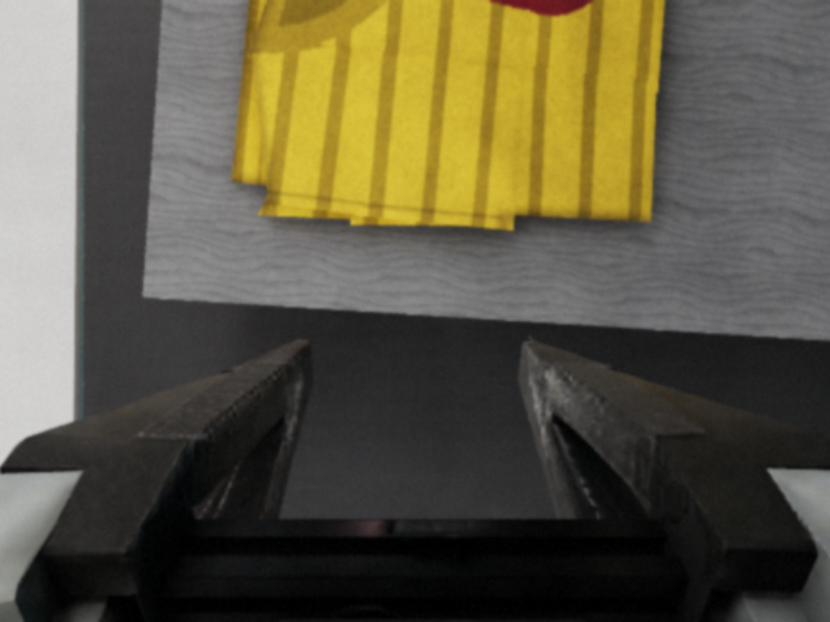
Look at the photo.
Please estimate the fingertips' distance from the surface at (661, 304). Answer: 9.0 inches.
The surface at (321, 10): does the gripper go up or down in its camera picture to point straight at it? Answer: Up.
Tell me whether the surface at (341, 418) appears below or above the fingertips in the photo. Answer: Below.
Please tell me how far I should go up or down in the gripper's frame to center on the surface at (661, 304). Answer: 3.1 inches down.
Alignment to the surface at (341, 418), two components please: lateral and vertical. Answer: 1.7 inches left; 7.5 inches down.
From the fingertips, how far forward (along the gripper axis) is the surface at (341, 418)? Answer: 8.5 inches.
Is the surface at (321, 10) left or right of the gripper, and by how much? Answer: 1.7 inches left.
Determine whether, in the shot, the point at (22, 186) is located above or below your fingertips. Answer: Above.
